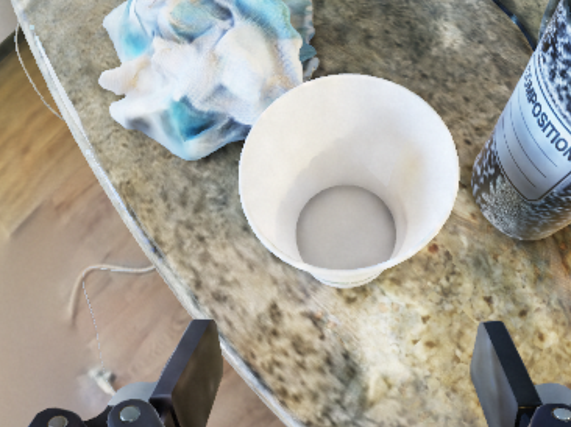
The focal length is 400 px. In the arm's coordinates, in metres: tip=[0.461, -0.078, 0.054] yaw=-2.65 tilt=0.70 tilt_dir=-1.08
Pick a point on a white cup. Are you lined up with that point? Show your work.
White cup: at (334, 194)
Going straight down, the gripper lands at: (344, 341)
Gap right in the image ≈ -0.006 m
Gap up in the image ≈ 0.094 m
Image right, in the arm's axes = (cos(yaw), sin(yaw)) = (cos(-2.65), sin(-2.65)) = (-0.882, -0.472)
Image up, in the arm's axes = (-sin(yaw), cos(yaw)) = (0.472, -0.882)
Move = gap right * image right + gap up * image up = -0.006 * (-0.882, -0.472) + 0.094 * (0.472, -0.882) = (0.050, -0.080) m
Goal = tip + move = (0.461, -0.078) + (0.050, -0.080) = (0.511, -0.158) m
Length of the move = sqrt(0.050^2 + (-0.080)^2) = 0.094 m
Lined up (within 0.02 m)? 0.094 >= 0.02, so no
